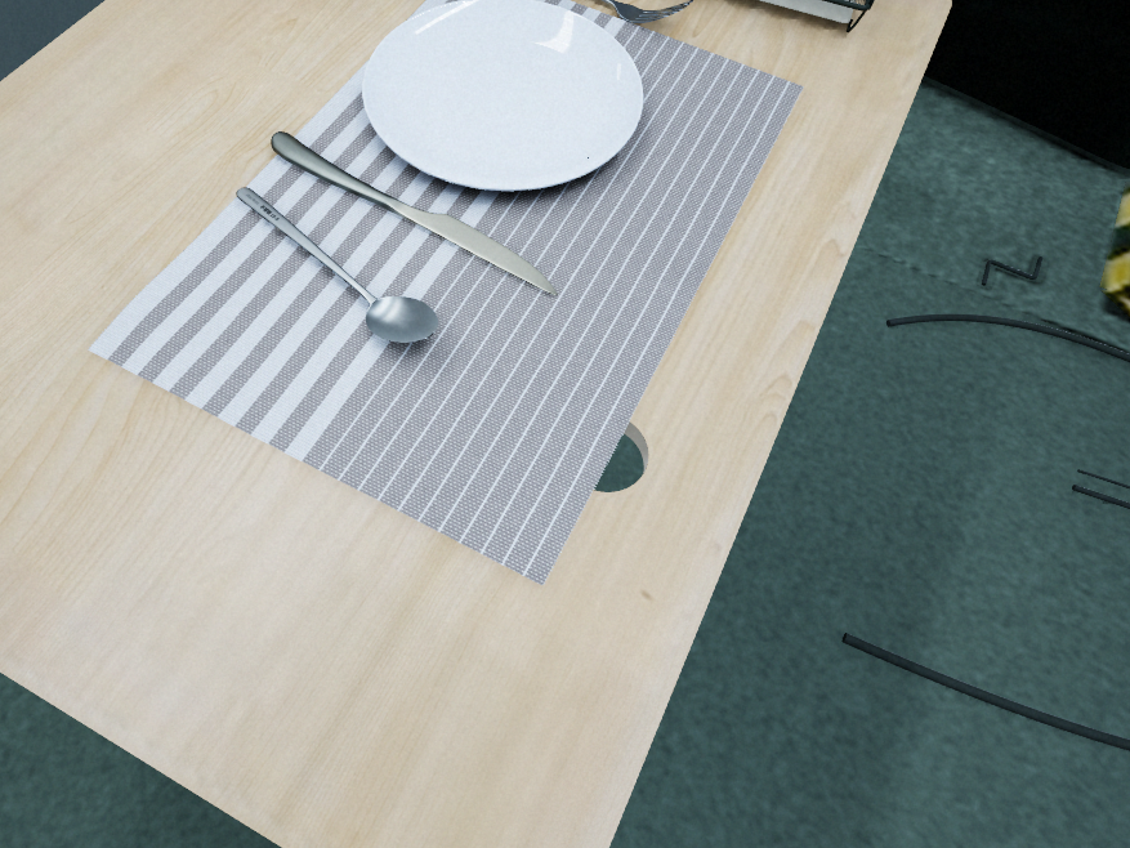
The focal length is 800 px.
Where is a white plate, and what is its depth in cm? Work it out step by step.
Location: (513, 110)
Edge pixels: (362, 94), (642, 94)
Size in the image = 642 - 362 = 280 px
Real size ≈ 20.2 cm
Depth = focal length * real size / size in the image = 800 * 20.2 / 280 = 57.7 cm
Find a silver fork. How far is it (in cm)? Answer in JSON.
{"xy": [637, 16], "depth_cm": 65.4}
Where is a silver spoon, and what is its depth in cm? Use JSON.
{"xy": [410, 329], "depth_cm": 48.8}
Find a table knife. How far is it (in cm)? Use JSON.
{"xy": [289, 144], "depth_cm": 55.6}
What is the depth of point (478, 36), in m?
0.626
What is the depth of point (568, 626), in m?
0.416
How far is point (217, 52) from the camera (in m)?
0.613
